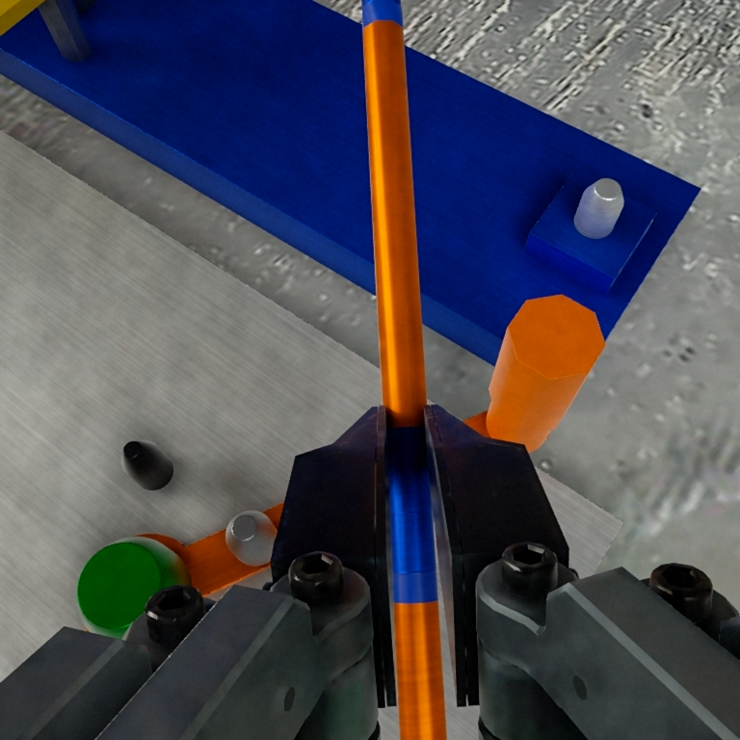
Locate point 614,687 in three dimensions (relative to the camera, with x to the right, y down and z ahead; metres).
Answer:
(0.018, 0.023, 0.056)

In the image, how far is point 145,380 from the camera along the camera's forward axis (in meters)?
0.251

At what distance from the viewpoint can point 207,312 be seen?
0.856 feet

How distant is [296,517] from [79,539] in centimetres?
16.6

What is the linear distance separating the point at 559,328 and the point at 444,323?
0.087 metres

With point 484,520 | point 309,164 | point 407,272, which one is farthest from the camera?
point 309,164

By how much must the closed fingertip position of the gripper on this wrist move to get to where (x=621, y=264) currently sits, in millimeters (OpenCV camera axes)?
(77, -44, 109)

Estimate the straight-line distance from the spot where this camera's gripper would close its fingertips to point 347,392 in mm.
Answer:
108

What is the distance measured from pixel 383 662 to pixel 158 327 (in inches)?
7.62

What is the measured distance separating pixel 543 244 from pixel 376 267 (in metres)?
0.131

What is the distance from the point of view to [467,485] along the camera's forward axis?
0.308 ft

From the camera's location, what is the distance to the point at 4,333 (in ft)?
0.852

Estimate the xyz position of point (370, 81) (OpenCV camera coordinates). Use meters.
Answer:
(0.000, -0.056, 0.147)

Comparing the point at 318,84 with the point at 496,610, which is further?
the point at 318,84

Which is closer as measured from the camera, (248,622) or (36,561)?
(248,622)

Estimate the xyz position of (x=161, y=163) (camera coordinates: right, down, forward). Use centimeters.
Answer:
(-8.5, -8.4, 30.8)

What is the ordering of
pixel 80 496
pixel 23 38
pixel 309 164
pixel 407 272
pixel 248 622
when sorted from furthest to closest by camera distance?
1. pixel 23 38
2. pixel 309 164
3. pixel 80 496
4. pixel 407 272
5. pixel 248 622

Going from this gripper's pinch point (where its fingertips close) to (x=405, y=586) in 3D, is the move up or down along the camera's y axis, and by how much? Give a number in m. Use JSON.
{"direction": "down", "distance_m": 0.028}

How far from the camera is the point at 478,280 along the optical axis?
262 mm

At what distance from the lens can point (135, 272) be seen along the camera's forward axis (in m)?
0.268

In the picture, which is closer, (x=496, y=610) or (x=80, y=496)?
(x=496, y=610)

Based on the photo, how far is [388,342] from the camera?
137 millimetres

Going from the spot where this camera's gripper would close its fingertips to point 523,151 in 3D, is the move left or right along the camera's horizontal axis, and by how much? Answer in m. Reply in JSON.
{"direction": "right", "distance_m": 0.052}

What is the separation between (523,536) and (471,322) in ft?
0.584

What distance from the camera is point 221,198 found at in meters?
0.299

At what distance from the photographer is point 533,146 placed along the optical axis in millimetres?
285
